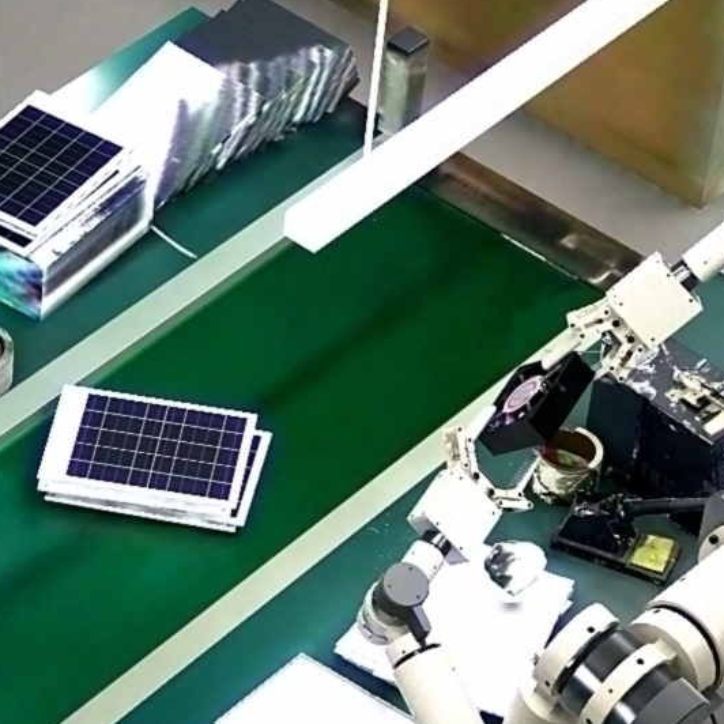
Question: What is the distance between the black fan @ (517, 426) and point (241, 698), measured point to point? Report lengths in metres.
Answer: Approx. 0.47 m

Question: Tell me the distance between point (483, 101) and the black iron stand @ (588, 540). Report lengths in metres.
Answer: Approx. 1.13 m

Question: Looking at this photo, what's the depth of the black fan @ (517, 426)? Report lengths in metres.
Answer: Approx. 4.45 m

Question: Looking at this photo, is point (241, 698) farther from the camera than point (407, 44)?
Answer: No

Question: Camera distance of the black iron stand @ (588, 540)? Report lengths in metres.
Answer: Approx. 4.73 m

Question: Verify: point (449, 448) has smaller depth from the camera than point (252, 154).
Answer: Yes

Question: Which is the more distant of point (293, 124) and point (483, 101)?
Answer: Point (293, 124)

Question: From where this photo was taken, how far away is point (697, 380)? Report lengths in metres.
Answer: Approx. 4.76 m

